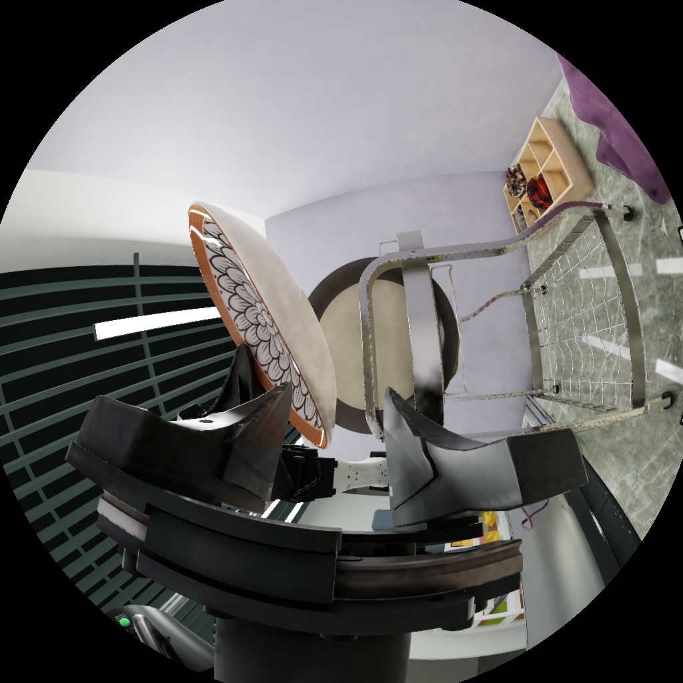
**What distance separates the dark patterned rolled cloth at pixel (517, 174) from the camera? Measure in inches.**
14.3 inches.

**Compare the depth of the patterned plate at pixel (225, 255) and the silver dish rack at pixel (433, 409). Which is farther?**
The silver dish rack.

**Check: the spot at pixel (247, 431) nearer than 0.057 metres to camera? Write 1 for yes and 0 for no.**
0

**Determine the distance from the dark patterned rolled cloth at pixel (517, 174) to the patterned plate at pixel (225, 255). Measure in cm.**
59.8 centimetres.

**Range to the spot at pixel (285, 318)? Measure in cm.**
9.3 centimetres.

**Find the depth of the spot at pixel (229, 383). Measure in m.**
0.271 metres.

